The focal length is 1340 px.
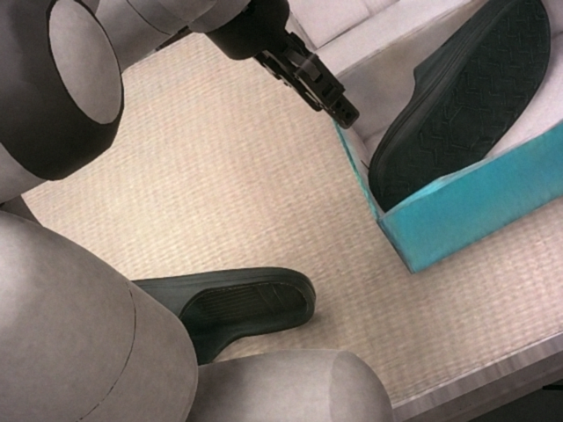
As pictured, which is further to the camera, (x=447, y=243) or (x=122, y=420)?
(x=447, y=243)

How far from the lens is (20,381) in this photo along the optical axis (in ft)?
2.280

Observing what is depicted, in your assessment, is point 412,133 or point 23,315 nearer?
point 23,315

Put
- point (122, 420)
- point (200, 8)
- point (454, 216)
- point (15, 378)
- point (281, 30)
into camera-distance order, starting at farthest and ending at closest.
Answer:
point (454, 216), point (281, 30), point (200, 8), point (122, 420), point (15, 378)

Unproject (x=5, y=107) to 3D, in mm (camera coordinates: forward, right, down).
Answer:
(643, -133, -50)

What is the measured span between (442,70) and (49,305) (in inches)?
28.26

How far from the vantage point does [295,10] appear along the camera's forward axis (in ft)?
5.090

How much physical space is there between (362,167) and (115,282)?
0.641m

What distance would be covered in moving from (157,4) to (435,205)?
0.375 metres

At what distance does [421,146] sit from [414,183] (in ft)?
0.125

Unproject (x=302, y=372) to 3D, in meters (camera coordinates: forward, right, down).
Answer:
(0.861, 0.013, 0.104)

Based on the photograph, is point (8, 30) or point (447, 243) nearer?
point (8, 30)

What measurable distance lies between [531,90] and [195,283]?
399 mm

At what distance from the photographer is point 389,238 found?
4.240 feet

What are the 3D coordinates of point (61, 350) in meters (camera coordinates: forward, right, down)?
(0.699, -0.115, 0.073)

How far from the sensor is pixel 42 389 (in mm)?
704

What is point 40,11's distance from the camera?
25.73 inches

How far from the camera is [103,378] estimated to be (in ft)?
2.383

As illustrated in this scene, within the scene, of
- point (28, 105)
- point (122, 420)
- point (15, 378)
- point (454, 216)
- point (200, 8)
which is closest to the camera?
point (28, 105)

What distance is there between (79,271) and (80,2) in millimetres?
142

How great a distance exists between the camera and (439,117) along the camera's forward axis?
1.323 meters

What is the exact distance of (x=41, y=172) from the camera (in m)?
0.672

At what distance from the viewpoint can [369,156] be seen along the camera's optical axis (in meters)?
1.438
